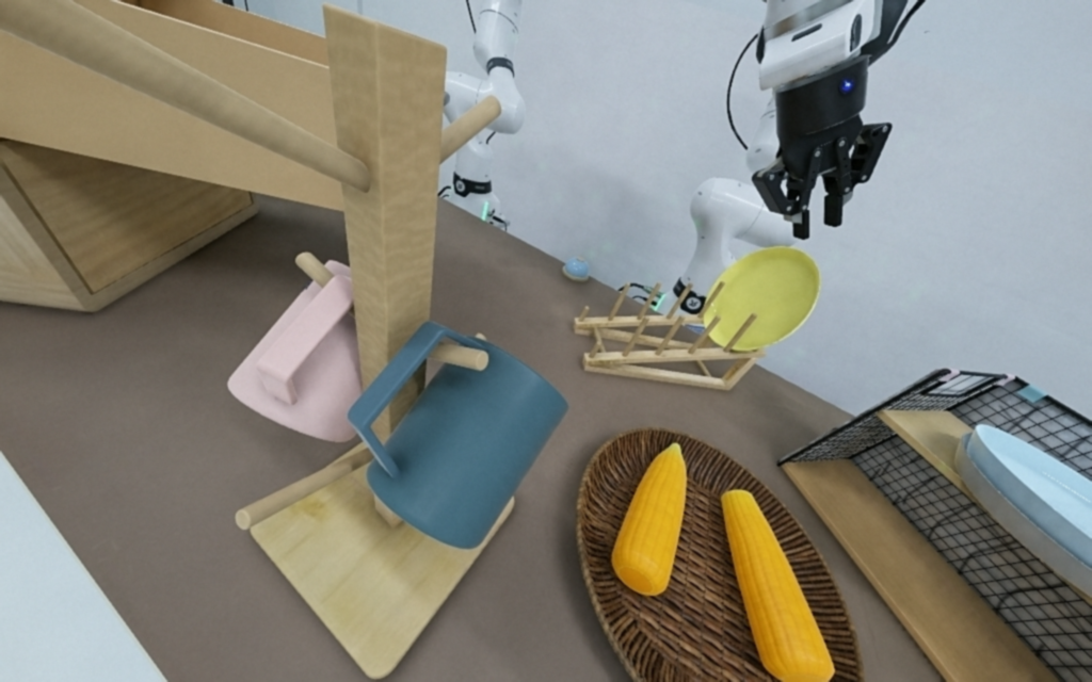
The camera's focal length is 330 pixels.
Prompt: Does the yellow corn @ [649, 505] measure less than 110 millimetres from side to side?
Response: Yes

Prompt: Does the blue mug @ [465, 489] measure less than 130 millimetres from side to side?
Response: Yes

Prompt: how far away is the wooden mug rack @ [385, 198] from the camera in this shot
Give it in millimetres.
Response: 112 millimetres

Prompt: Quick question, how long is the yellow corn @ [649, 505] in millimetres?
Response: 165 millimetres

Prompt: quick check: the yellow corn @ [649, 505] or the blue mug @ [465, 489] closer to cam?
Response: The blue mug

